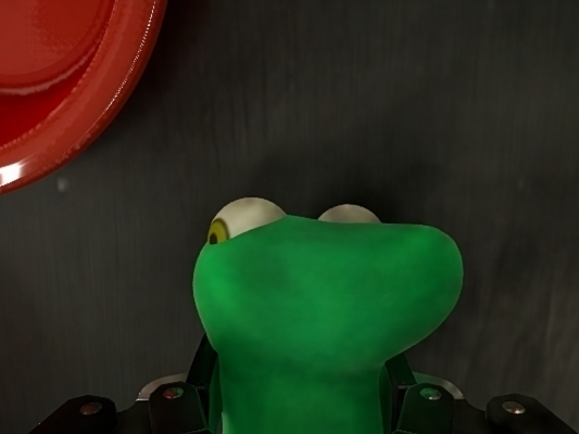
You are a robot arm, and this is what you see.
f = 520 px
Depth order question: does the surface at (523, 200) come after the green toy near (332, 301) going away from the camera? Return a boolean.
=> True
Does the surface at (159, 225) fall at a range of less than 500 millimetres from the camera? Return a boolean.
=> True
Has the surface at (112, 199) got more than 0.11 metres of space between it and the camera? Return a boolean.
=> True
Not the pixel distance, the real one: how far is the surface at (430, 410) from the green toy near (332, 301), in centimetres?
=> Somewhere around 3.4 centimetres.
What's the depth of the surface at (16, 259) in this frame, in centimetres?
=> 23.3 centimetres.
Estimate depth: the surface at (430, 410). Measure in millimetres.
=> About 120 millimetres.
